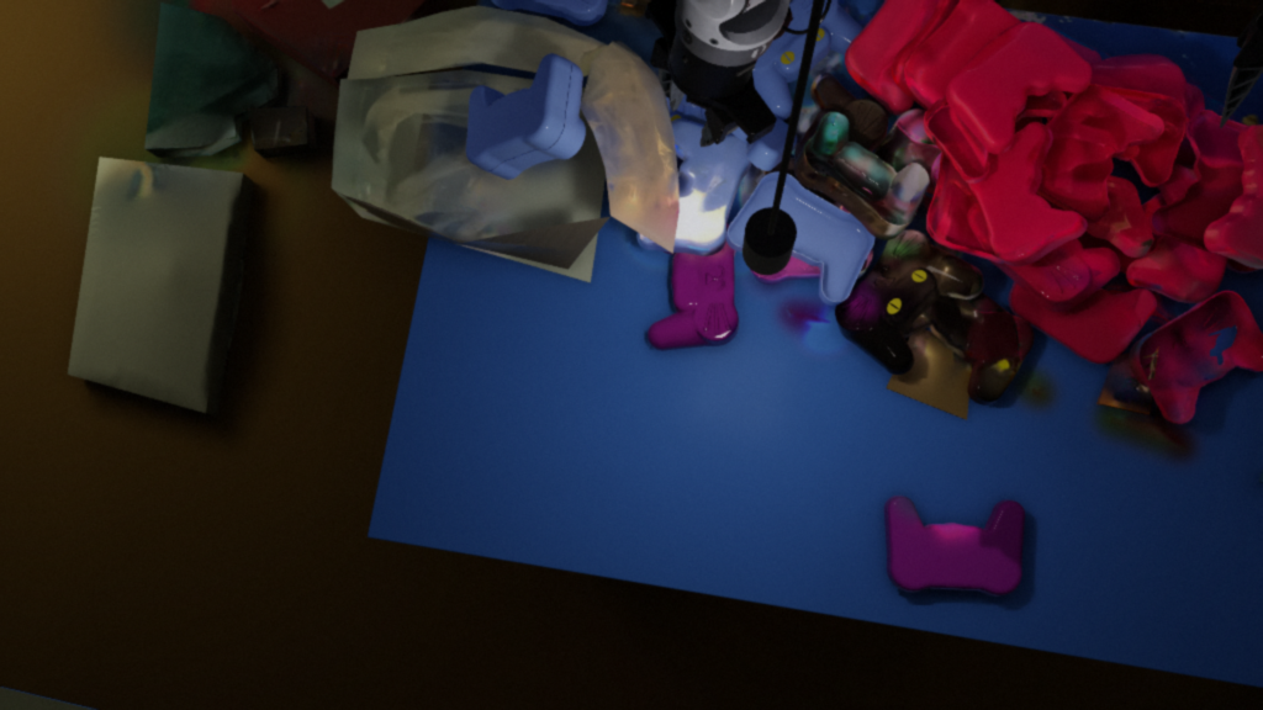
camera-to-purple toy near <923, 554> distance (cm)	112.0
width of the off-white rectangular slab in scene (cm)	20.6
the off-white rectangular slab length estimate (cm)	31.3
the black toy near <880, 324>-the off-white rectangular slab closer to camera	black toy
